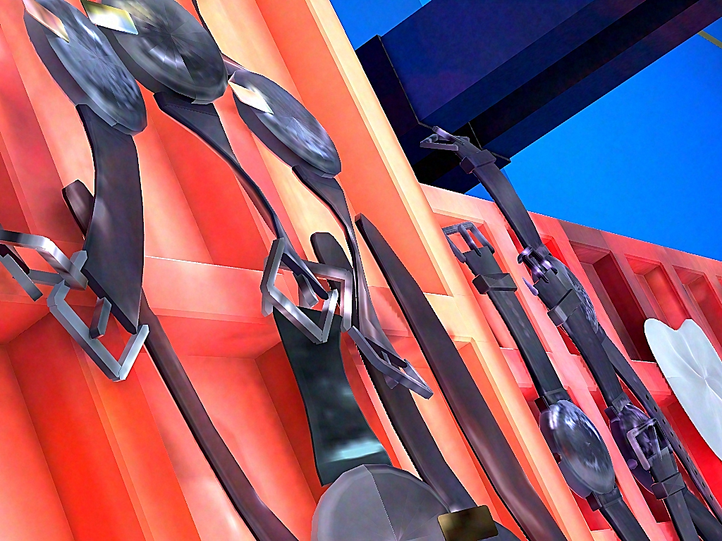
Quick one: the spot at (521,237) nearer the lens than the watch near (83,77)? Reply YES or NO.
NO
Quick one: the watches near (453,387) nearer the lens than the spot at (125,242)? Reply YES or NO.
NO
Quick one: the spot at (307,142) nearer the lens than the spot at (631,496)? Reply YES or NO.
YES
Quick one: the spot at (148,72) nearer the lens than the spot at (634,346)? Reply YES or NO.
YES
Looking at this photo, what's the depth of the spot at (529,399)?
71.6 cm
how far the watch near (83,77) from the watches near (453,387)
16.6 cm
